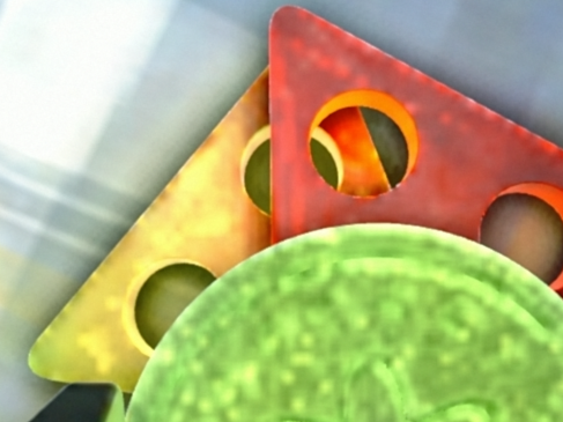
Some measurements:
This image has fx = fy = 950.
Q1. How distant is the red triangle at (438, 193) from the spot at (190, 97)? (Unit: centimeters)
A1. About 3.6 cm apart.

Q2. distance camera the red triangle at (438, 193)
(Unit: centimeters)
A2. Looks like 10.5 cm.

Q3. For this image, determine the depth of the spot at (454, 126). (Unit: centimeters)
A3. 10.6 cm.

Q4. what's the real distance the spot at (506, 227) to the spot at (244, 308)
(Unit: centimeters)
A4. Straight line: 5.1 cm.

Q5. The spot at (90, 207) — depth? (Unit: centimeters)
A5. The camera is 12.2 cm from the spot at (90, 207).

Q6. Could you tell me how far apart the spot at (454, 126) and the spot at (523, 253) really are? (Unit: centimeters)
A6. Best guess: 2.3 cm.

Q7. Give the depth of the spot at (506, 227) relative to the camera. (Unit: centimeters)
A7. Around 12.1 cm.

